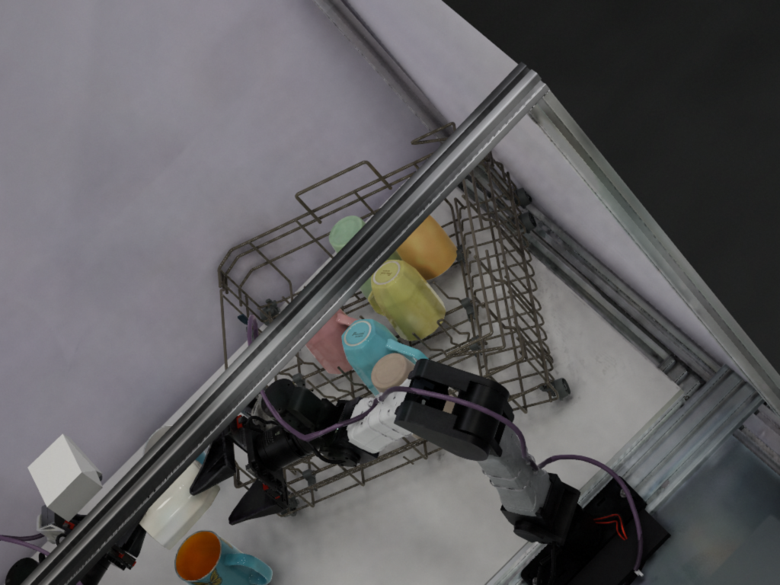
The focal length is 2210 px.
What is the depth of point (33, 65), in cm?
318.4
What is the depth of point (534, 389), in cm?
316.3
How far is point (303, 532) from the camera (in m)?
3.381
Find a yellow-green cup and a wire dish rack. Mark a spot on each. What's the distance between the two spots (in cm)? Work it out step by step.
Yellow-green cup: at (389, 281), depth: about 332.9 cm
Wire dish rack: at (561, 388), depth: about 322.1 cm
Difference in the image plane: about 29.5 cm
Depth difference = 332.9 - 322.1 = 10.8 cm
Straight-line distance = sqrt(difference in the image plane^2 + depth difference^2) = sqrt(29.5^2 + 10.8^2) = 31.4 cm
